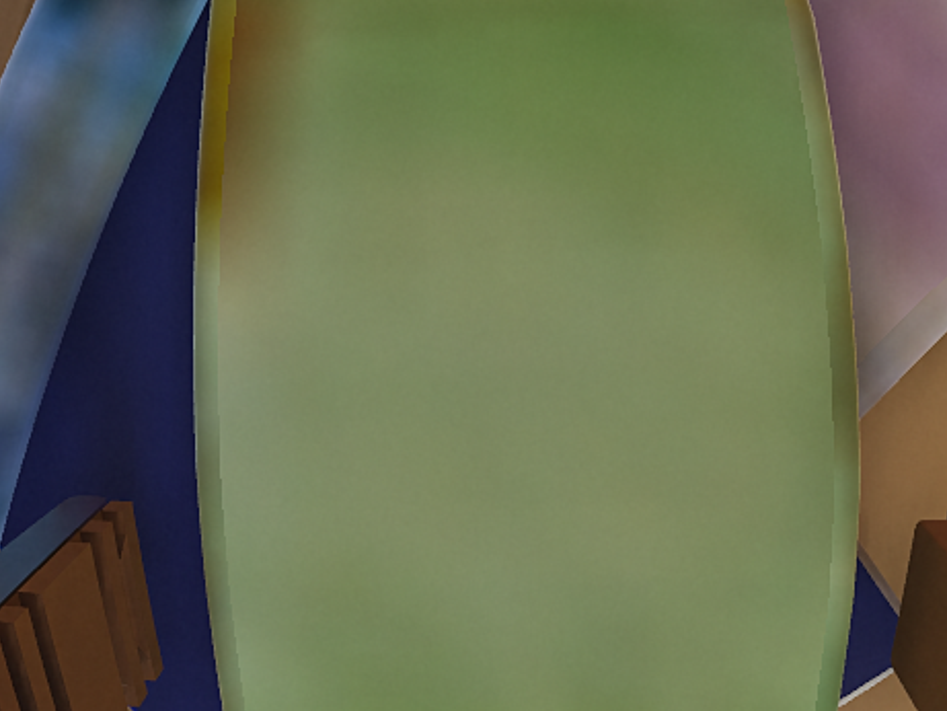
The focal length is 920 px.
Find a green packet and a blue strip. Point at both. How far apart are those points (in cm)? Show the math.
Green packet: pixel (543, 286), depth: about 6.2 cm
Blue strip: pixel (23, 175), depth: about 6.2 cm
Offset across the image: about 4.3 cm
Depth offset = 6.2 - 6.2 = 0.0 cm
Total distance = sqrt(offset across the image^2 + depth offset^2) = sqrt(4.3^2 + 0.0^2) = 4.3 cm
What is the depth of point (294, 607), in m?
0.07
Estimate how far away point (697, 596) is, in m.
0.07
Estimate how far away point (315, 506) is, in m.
0.07
